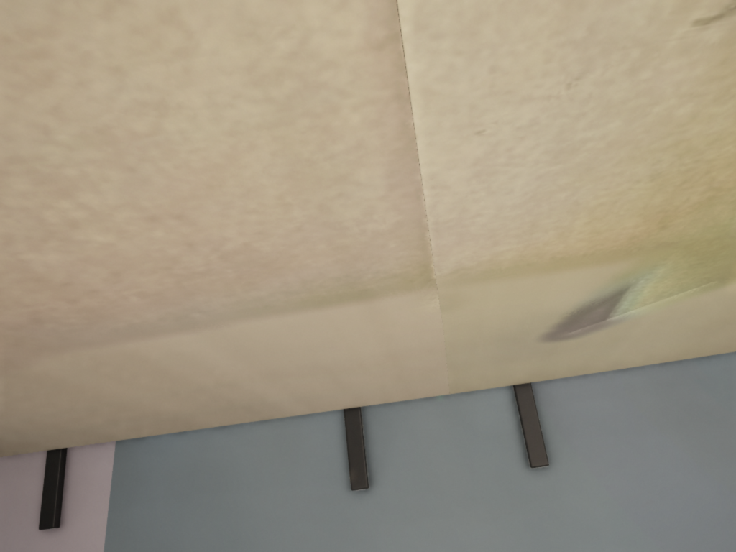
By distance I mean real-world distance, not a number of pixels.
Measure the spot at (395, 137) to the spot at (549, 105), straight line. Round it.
11cm
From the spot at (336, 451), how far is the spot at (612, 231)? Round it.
91cm
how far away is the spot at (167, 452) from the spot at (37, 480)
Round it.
33cm
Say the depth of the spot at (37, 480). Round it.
139cm
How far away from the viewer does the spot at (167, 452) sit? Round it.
137cm
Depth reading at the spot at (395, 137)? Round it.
40cm
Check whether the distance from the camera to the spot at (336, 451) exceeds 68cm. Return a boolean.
true
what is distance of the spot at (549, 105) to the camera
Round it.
39cm
